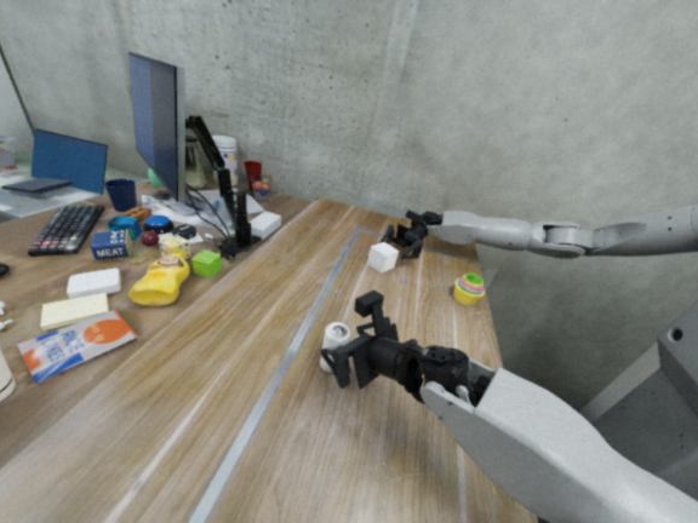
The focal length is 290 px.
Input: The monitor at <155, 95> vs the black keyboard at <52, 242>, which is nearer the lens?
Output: black keyboard
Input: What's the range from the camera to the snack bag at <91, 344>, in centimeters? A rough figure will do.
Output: 56
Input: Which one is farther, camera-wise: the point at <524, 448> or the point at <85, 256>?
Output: point at <85, 256>
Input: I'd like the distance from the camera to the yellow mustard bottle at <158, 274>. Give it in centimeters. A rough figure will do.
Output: 71
